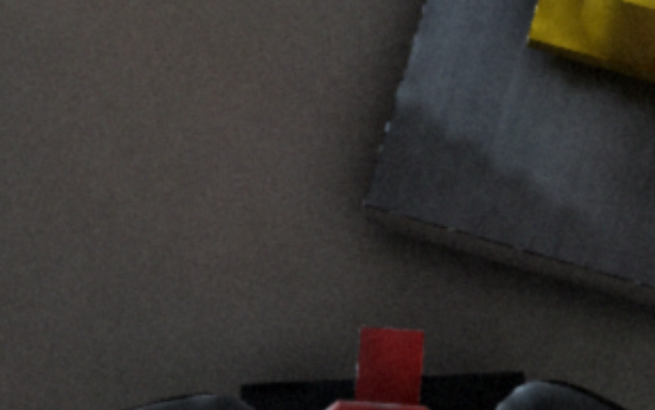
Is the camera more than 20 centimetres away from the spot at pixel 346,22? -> yes
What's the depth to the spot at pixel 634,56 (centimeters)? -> 22.4 centimetres or so.
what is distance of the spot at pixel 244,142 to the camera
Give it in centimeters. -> About 25.7 centimetres.
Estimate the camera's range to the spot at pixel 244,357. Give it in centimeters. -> Close to 24.9 centimetres.
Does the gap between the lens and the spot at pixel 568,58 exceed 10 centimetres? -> yes
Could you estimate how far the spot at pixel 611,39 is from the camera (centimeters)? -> 22.0 centimetres, roughly.
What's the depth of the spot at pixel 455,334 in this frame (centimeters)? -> Maybe 24.7 centimetres.
